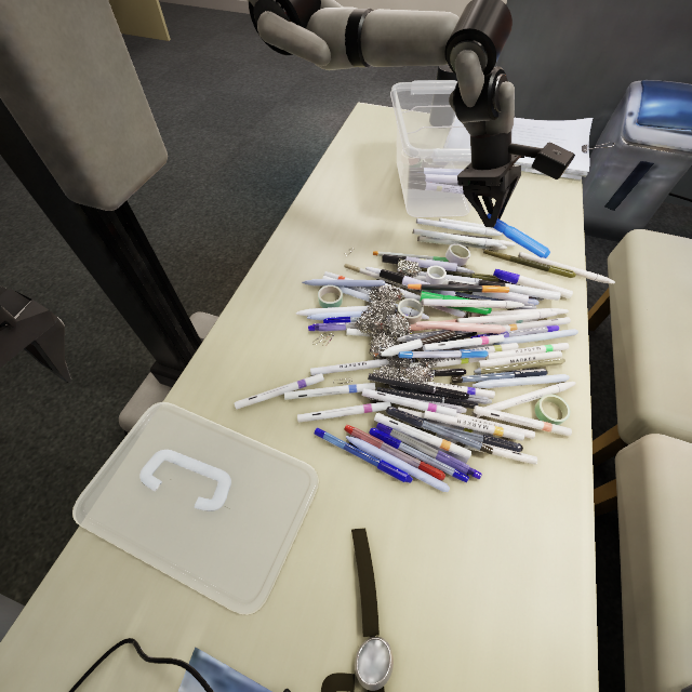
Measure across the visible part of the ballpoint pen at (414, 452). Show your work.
Real size ≈ 14.3 cm
Endpoints: (369, 430), (468, 479)
Apparent size = sqrt((468 - 369)^2 + (479 - 430)^2) = 110 px
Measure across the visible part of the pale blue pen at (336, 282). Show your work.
Real size ≈ 15.0 cm
Endpoints: (301, 282), (384, 282)
Apparent size = 384 - 301 = 83 px
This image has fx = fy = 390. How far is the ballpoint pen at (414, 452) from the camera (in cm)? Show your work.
Depth = focal length * real size / apparent size = 390 * 14.3 / 110 = 50.7 cm
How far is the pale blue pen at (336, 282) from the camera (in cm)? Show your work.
Depth = focal length * real size / apparent size = 390 * 15.0 / 83 = 70.5 cm
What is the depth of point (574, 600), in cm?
44.3
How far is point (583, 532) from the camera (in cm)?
48.3
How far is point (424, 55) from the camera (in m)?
0.493
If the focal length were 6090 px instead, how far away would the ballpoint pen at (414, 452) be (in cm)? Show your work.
Depth = focal length * real size / apparent size = 6090 * 14.3 / 110 = 791.7 cm
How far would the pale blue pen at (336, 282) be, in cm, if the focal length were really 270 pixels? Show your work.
Depth = focal length * real size / apparent size = 270 * 15.0 / 83 = 48.8 cm
